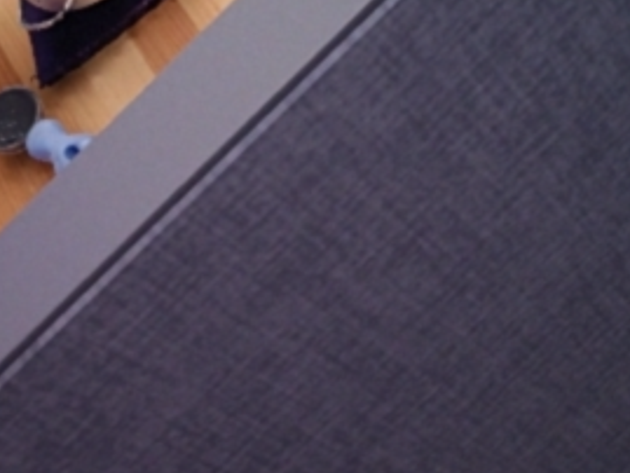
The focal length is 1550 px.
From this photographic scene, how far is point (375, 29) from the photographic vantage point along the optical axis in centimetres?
33.4

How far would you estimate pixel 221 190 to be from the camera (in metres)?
0.341

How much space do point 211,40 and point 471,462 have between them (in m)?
0.186

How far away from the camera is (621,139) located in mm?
409

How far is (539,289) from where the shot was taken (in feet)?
1.427

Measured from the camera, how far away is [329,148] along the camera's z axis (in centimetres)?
35.1

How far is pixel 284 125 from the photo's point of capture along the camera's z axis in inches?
13.30

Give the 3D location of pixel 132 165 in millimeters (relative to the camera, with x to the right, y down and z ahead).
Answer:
(-41, -16, 345)

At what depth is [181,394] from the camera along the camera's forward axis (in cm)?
38.0

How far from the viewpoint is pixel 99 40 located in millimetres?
742

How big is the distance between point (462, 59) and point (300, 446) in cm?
12.4

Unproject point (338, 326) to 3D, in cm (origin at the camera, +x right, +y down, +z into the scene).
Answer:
(0.6, 2.3, 39.6)

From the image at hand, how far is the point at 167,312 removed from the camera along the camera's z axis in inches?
14.08

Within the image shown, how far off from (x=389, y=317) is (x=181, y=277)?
74mm

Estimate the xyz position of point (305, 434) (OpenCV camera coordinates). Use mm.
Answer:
(-3, 53, 420)
